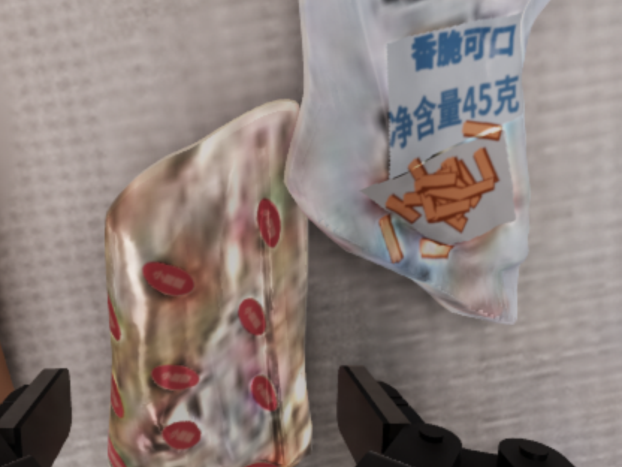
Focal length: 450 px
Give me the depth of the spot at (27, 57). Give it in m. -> That's 0.168 meters.
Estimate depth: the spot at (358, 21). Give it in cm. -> The depth is 15.9 centimeters.
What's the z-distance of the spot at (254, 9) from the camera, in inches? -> I'd say 7.5 inches.
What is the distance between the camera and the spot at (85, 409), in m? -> 0.193 meters.
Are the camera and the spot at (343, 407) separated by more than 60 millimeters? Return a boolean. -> True
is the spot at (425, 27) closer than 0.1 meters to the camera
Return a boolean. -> False
